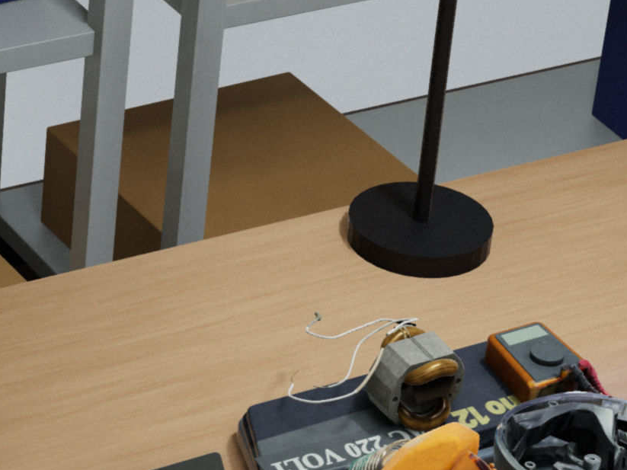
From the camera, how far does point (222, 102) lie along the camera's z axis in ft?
11.615

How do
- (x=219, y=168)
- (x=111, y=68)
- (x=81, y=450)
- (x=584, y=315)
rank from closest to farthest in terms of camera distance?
1. (x=81, y=450)
2. (x=584, y=315)
3. (x=111, y=68)
4. (x=219, y=168)

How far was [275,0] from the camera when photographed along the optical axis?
309.9 cm

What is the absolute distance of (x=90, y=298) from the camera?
8.532 ft

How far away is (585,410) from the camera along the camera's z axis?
93.03 inches

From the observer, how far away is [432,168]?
2.688 meters

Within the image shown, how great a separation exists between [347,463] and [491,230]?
1.274 feet

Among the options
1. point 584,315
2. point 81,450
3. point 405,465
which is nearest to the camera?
point 405,465

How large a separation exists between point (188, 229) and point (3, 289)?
0.578 meters

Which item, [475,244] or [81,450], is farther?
[475,244]

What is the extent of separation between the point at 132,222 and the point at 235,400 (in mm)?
865

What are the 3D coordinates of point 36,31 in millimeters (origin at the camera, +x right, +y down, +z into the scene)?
(-249, -183, 2988)

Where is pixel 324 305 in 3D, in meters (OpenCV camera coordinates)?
(0.009, 0.056, 2.628)

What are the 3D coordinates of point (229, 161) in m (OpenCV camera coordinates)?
(-0.087, -0.077, 3.434)

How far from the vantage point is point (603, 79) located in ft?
12.489

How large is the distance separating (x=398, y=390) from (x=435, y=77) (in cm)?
33.9

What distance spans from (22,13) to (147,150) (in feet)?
1.462

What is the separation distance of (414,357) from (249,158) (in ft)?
3.462

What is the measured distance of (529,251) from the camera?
2.730 m

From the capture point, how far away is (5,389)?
8.139 ft

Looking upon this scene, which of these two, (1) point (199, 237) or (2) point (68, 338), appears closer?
(2) point (68, 338)

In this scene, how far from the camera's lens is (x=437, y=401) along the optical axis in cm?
244.2

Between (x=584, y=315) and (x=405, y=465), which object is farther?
(x=584, y=315)
